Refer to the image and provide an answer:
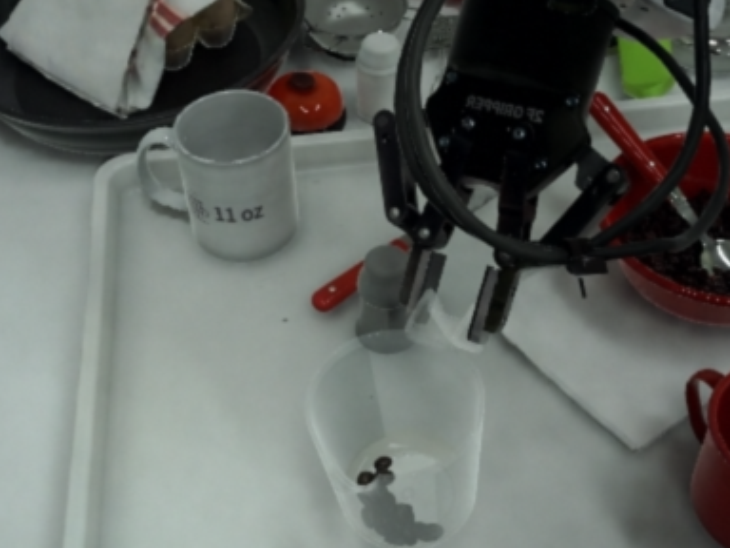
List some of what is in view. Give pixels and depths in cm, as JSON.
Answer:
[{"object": "spoon", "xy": [614, 118], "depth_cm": 71.1}, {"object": "white mug", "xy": [242, 145], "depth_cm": 75.6}, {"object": "clear plastic cup", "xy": [426, 385], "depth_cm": 51.0}]

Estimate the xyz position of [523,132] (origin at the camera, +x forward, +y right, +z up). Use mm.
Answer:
(483, 75, 67)

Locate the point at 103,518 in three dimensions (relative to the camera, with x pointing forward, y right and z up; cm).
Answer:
(59.5, -15.5, -14.4)

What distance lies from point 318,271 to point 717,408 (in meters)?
0.30

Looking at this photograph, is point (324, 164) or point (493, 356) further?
point (324, 164)

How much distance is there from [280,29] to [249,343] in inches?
14.19

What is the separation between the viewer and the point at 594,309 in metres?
0.69

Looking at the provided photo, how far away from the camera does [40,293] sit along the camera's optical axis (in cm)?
73.0

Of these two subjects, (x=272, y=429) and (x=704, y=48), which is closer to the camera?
(x=704, y=48)

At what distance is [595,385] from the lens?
0.65m

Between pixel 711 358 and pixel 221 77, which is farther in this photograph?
pixel 221 77

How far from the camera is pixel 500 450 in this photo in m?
0.63

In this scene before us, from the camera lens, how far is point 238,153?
0.76 metres

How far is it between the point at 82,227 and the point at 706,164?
0.47 meters

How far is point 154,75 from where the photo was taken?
2.815 feet

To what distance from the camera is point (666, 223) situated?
2.403 ft

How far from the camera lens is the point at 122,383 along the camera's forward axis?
26.26 inches

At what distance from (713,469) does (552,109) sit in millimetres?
216
